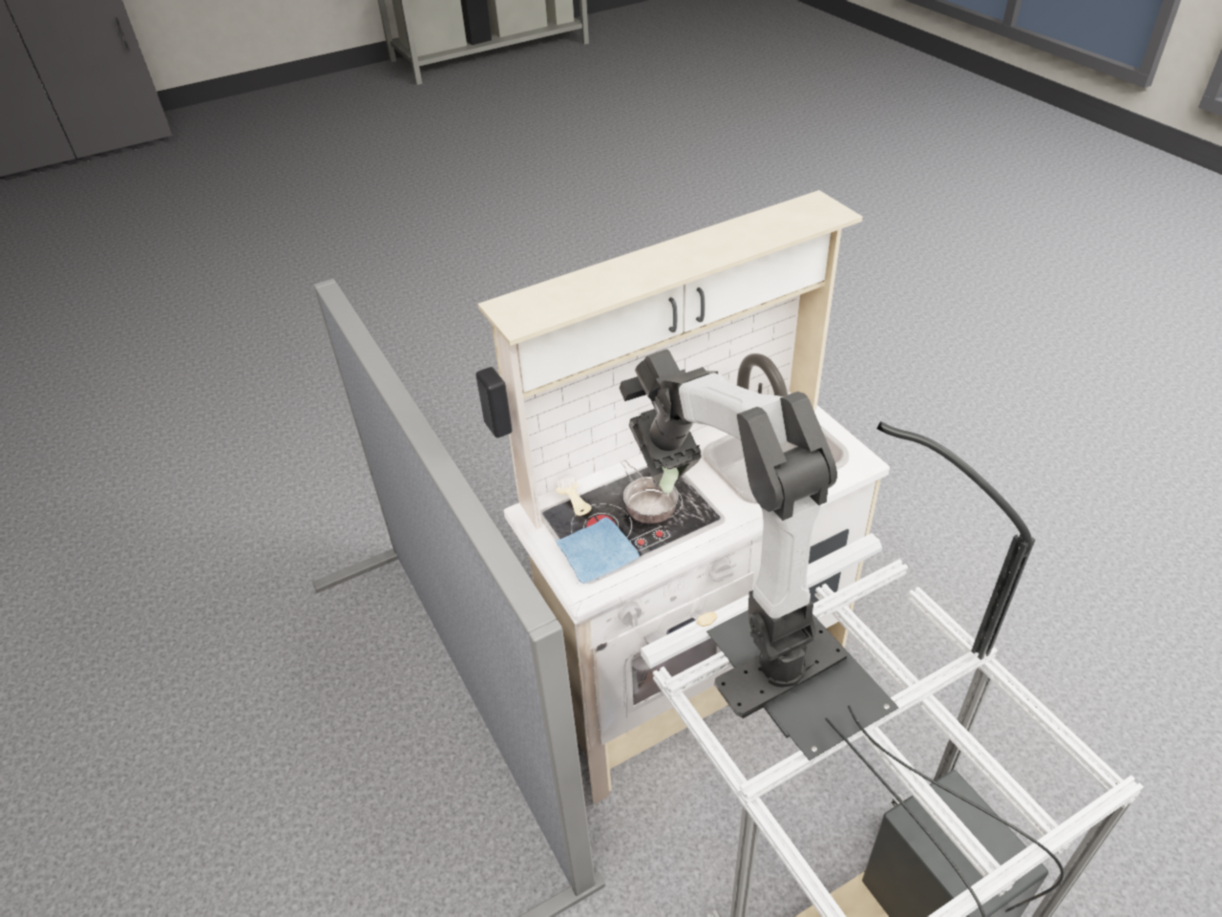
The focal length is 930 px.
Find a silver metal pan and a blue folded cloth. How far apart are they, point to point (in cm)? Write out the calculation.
Silver metal pan: pixel (647, 506), depth ≈ 165.7 cm
Blue folded cloth: pixel (588, 546), depth ≈ 158.5 cm
Offset in the image plane ≈ 12.2 cm
Depth offset = 165.7 - 158.5 = 7.2 cm
Distance = √(offset in the image plane² + depth offset²) = √(12.2² + 7.2²) = 14.2 cm
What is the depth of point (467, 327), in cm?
322.7
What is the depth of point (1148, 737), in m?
1.99
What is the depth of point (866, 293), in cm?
327.2
